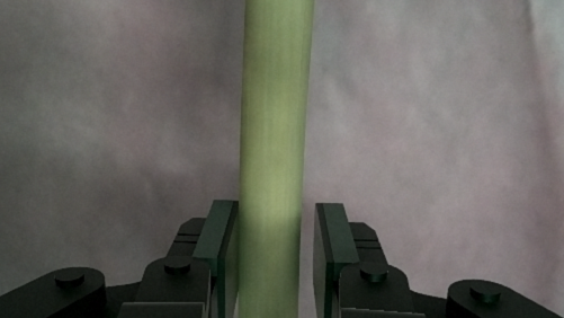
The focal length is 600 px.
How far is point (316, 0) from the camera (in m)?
0.180
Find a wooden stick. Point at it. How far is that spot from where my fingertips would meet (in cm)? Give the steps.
Where the fingertips would meet: at (277, 248), depth ≈ 14.9 cm
Wooden stick: at (265, 170), depth ≈ 13.8 cm
Forward = object depth - fingertip depth = 13.8 - 14.9 = -1.1 cm
Right of the fingertips ≈ -0.3 cm
Down from the fingertips ≈ -1.9 cm
Total distance = √(forward² + right² + down²) = √((-1.1)² + (-0.3)² + (-1.9)²) = 2.2 cm
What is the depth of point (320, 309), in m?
0.130
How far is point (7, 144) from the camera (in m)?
0.200
